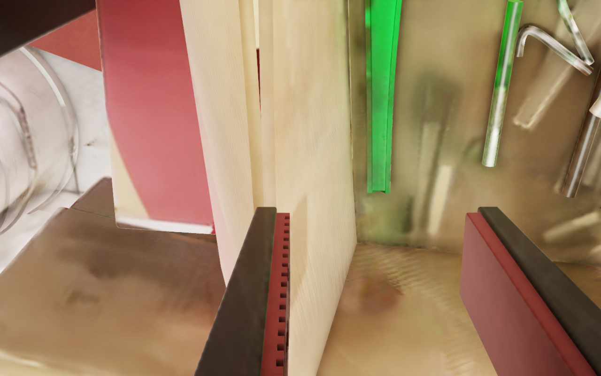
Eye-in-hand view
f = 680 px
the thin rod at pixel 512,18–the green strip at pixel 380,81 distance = 62 mm
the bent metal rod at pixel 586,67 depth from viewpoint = 289 mm
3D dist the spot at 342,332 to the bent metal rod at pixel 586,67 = 154 mm
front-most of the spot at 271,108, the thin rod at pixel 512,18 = The spot at 271,108
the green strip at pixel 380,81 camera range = 305 mm
